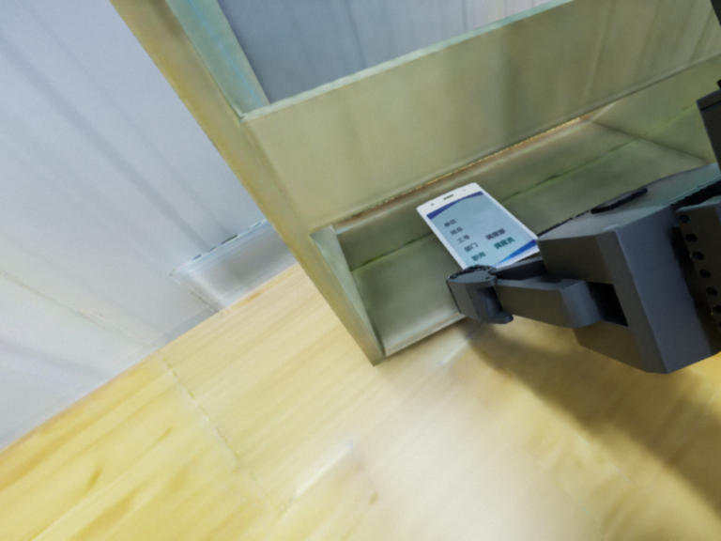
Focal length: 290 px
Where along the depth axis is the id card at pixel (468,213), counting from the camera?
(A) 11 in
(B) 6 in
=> (A)
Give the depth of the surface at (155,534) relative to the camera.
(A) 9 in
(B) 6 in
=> (A)
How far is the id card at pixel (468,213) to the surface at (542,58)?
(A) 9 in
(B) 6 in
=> (B)
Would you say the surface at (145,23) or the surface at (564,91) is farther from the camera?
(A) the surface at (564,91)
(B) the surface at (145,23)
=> (A)
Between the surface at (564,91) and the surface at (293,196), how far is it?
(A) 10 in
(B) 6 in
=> (B)
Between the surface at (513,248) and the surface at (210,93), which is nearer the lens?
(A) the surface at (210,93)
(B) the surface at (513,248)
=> (A)
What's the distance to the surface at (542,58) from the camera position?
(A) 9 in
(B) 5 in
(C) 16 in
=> (B)
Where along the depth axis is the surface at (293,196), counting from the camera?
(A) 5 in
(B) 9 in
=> (A)
